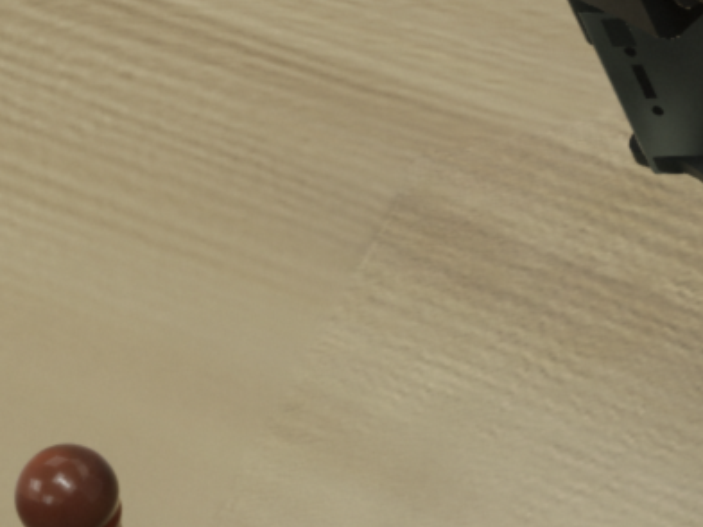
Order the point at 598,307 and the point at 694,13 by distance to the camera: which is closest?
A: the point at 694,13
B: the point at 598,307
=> A
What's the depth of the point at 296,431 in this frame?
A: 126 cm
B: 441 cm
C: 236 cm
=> A
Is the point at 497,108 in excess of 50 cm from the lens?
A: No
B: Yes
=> B
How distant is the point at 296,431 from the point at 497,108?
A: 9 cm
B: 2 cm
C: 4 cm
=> A
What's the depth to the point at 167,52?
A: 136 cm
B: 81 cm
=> A
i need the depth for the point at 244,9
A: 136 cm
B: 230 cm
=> A
